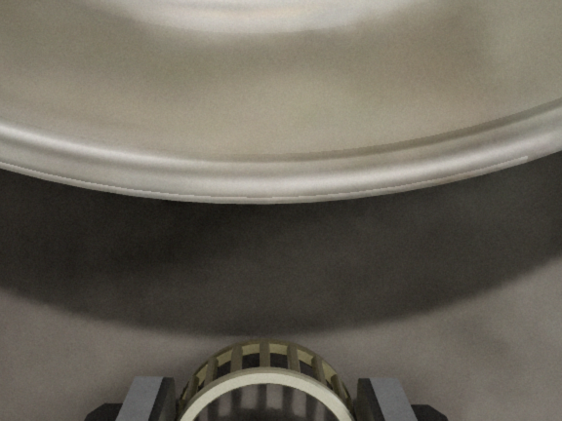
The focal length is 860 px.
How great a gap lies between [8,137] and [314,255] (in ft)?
0.228

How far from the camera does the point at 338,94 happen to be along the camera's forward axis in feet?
0.416

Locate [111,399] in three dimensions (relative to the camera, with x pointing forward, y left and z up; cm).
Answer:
(16.4, 3.3, -3.6)

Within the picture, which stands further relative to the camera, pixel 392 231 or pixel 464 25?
pixel 392 231

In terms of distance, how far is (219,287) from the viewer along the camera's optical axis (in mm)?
162

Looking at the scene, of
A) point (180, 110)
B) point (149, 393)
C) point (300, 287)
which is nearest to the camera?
point (180, 110)

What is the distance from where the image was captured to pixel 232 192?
0.111 meters

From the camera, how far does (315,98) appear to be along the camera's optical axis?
126mm

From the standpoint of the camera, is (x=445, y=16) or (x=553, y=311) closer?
(x=445, y=16)

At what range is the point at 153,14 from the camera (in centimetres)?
14.9

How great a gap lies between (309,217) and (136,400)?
0.153 feet

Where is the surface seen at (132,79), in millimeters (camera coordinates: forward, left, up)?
(128, 22, 20)

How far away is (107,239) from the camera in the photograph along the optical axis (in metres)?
0.159

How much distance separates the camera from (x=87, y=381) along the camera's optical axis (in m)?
0.164

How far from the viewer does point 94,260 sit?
0.525ft

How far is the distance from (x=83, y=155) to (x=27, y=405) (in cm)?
7.4
